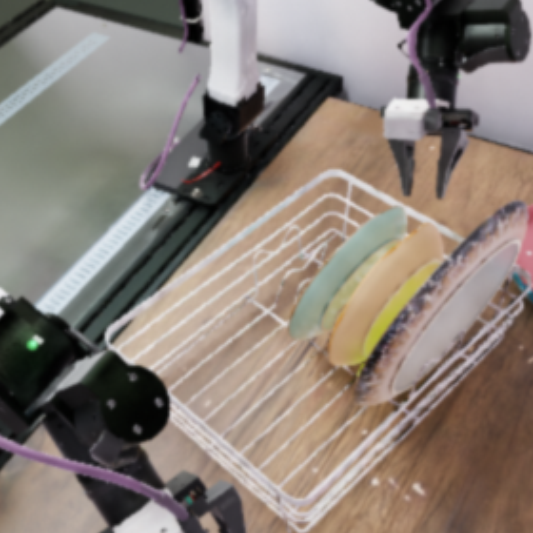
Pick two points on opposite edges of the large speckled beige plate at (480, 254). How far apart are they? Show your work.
True span: about 26.0 cm
Opposite edges: (360, 405), (527, 211)
Span in pixels = sqrt((527 - 360)^2 + (405 - 211)^2) = 256 px
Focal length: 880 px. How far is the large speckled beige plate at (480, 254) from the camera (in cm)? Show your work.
Depth = focal length * true span / span in pixels = 880 * 26.0 / 256 = 89.4 cm
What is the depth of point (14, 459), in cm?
101.1
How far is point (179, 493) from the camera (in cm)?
69.4
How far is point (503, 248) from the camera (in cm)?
88.1
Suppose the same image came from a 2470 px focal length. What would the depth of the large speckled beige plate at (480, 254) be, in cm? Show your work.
Depth = focal length * true span / span in pixels = 2470 * 26.0 / 256 = 250.9 cm
